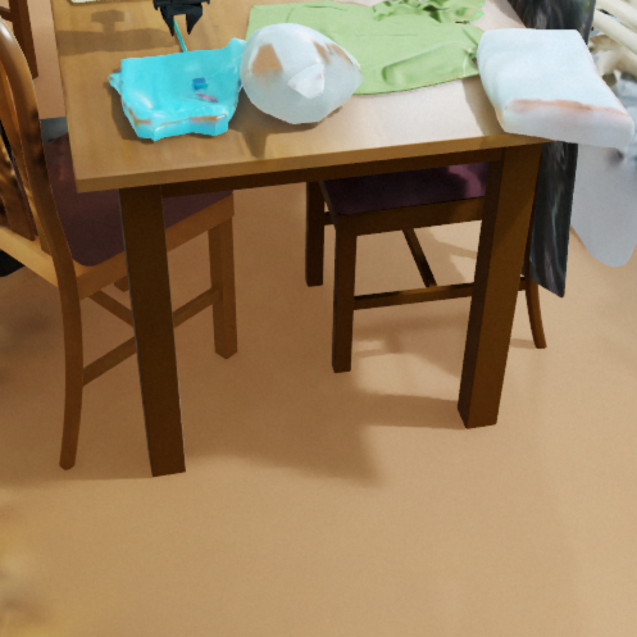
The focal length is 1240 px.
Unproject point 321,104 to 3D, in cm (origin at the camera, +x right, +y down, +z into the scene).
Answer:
(0.5, -35.9, 211.3)

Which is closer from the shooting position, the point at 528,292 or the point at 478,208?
the point at 478,208

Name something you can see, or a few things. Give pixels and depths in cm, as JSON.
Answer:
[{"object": "white folded cloth", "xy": [532, 98], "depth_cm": 210.4}, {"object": "blue plastic bag", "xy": [148, 82], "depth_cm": 223.1}, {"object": "chair", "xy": [39, 182], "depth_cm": 217.6}]

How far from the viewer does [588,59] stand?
222.4 centimetres

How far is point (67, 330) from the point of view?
7.970 feet

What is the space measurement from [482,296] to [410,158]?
38.2 cm

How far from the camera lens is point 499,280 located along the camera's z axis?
2448 mm

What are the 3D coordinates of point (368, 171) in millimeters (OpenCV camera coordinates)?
(89, -262, 2231)

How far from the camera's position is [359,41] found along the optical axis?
2373 mm

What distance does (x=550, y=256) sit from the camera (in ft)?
8.518

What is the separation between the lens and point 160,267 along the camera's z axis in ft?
7.369

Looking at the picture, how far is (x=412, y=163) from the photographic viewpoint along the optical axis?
2241 mm

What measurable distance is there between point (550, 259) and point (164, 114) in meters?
0.908

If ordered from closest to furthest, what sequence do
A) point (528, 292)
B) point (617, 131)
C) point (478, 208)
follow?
point (617, 131), point (478, 208), point (528, 292)

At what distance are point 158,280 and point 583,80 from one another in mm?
825

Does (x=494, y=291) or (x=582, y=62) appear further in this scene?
(x=494, y=291)

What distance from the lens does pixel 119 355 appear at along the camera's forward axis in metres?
2.588

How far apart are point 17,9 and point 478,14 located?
1.707 metres
